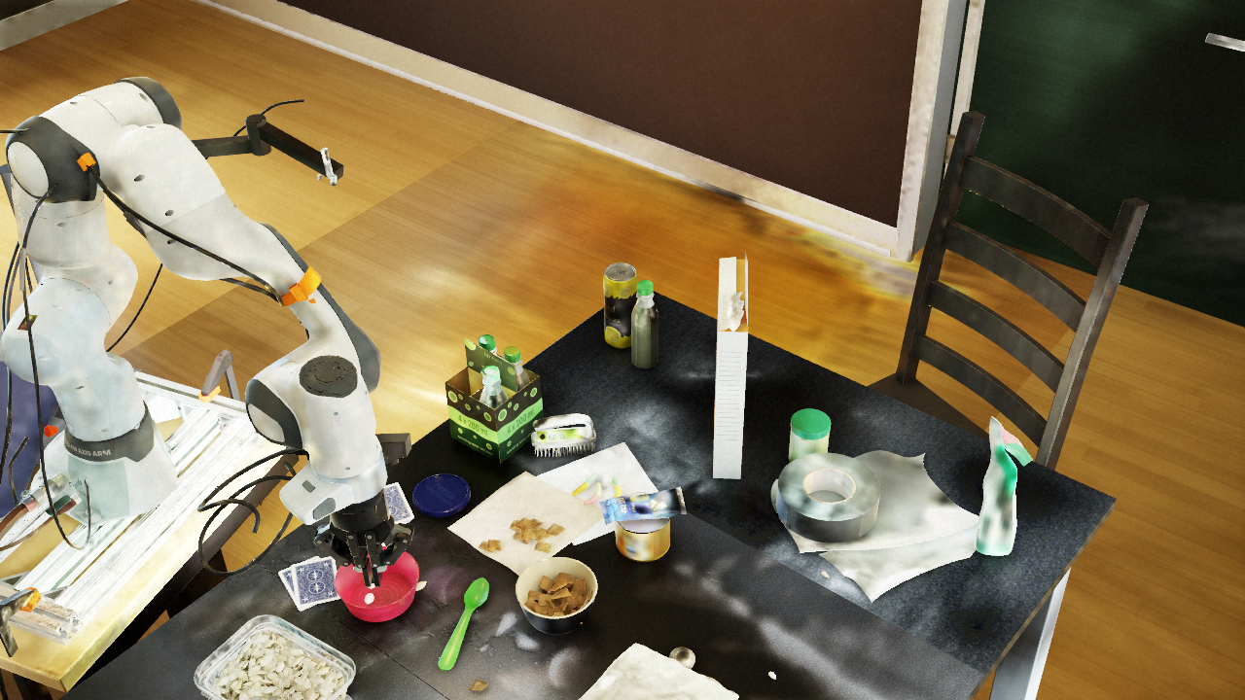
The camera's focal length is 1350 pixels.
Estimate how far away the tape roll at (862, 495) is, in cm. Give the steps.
True size ≈ 15.1 cm
Opposite edges: (777, 492), (878, 503)
Size in pixels = √((878 - 777)² + (503 - 492)²) = 102 px
Distance from the camera = focal length · true size / size in pixels = 1350 · 15.1 / 102 = 199.9 cm
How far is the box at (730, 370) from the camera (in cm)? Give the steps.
True size ≈ 34.8 cm
Opposite edges: (727, 478), (735, 256)
Size in pixels = √((735 - 727)² + (478 - 256)²) = 222 px
Distance from the camera = focal length · true size / size in pixels = 1350 · 34.8 / 222 = 211.6 cm
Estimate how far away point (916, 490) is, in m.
2.098
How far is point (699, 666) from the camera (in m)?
1.833
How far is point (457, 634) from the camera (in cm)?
187.2
